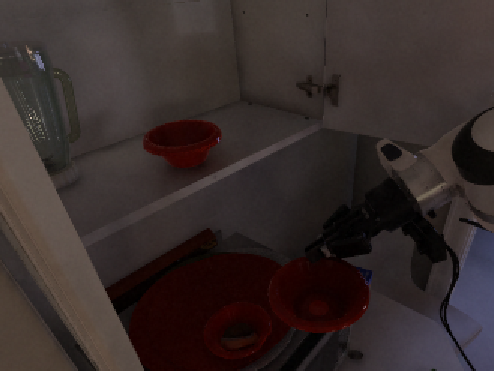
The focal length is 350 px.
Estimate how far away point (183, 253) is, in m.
1.044
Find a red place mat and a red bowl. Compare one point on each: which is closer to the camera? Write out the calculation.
Red place mat: pixel (150, 353), depth ≈ 78.1 cm
Red bowl: pixel (302, 299), depth ≈ 56.1 cm
Comparison: 56.1 < 78.1
Closer: red bowl
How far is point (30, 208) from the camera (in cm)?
13.6
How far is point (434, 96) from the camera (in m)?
0.696
